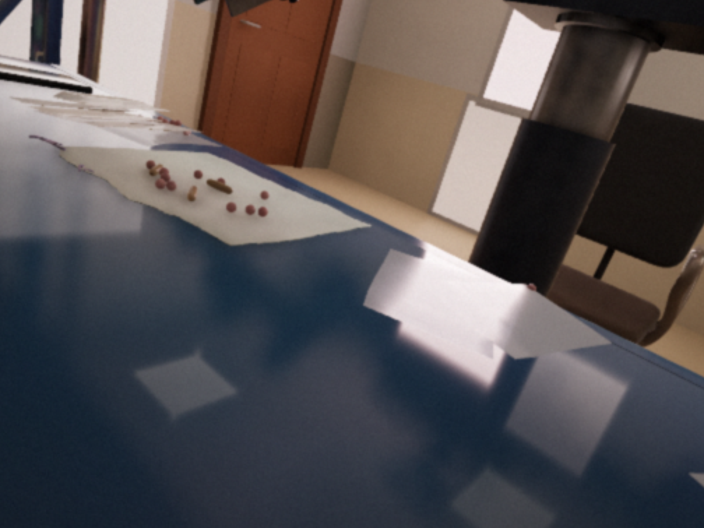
> What's the difference between how far the black phone located at (28, 77) is and how far the surface at (41, 233) is from the camera (inches)?
12.2 inches
> What's the difference between how far the white cloth located at (284, 214) is and how far the surface at (17, 458) is from the camera (inches)?
8.8 inches
> What's the difference between how far the translucent bag located at (171, 127) is and how far the surface at (288, 423) is from the camera (inches)?
11.7 inches
> What's the difference between how far the surface at (231, 169) is and how far the surface at (66, 226) is from the camera (inches)?
7.3 inches
